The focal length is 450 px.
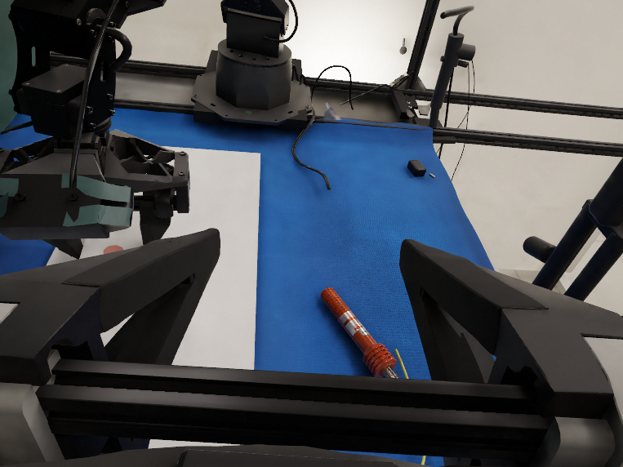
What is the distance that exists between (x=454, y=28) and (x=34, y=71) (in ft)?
1.982

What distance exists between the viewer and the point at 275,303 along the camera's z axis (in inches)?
19.55

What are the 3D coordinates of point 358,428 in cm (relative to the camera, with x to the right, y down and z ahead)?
(0.9, 3.5, 8.2)

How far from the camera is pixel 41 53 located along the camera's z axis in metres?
0.317

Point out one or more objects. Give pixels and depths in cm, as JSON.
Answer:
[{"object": "red soldering iron", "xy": [385, 361], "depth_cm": 42.7}]

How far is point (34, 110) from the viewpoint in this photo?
0.301 meters

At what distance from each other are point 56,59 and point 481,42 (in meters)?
0.935

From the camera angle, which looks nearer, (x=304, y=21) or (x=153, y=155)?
(x=153, y=155)

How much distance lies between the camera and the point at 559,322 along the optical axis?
0.089 meters

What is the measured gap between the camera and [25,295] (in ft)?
0.295

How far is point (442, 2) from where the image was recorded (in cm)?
102.8

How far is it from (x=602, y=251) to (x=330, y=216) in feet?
1.058

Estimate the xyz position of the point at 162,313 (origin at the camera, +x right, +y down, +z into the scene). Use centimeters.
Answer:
(-4.5, 2.4, 13.5)

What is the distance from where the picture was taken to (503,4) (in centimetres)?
103.9

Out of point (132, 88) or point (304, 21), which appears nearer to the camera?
point (132, 88)

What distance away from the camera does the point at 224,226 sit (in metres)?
0.556

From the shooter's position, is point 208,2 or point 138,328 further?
point 208,2

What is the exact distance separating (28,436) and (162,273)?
49mm
